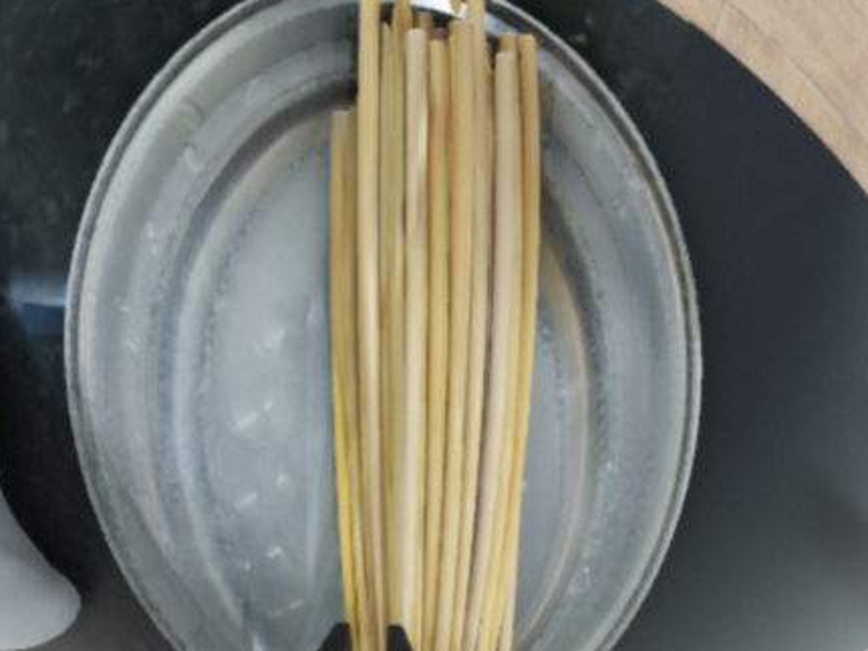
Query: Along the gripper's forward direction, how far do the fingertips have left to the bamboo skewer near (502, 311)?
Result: 3.6 cm
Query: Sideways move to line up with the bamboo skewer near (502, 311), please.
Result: 3.0 cm right
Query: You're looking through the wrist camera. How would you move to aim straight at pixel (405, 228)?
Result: 0.8 cm right and 8.5 cm up
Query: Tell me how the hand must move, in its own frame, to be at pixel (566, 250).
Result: 5.1 cm right, 7.9 cm up and 5.2 cm forward
